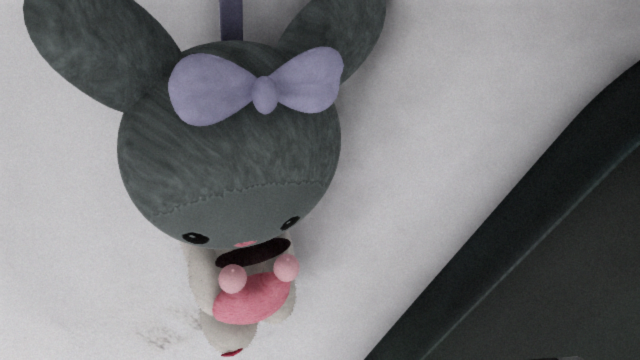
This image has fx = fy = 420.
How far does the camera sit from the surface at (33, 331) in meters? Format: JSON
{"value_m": 0.228}

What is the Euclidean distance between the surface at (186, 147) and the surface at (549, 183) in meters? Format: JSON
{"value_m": 0.105}

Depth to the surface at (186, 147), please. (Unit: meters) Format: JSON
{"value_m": 0.096}

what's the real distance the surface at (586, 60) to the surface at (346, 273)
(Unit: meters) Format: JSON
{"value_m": 0.113}

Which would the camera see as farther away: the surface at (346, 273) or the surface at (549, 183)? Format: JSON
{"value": "surface at (346, 273)"}

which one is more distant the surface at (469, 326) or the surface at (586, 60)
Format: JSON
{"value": "surface at (469, 326)"}

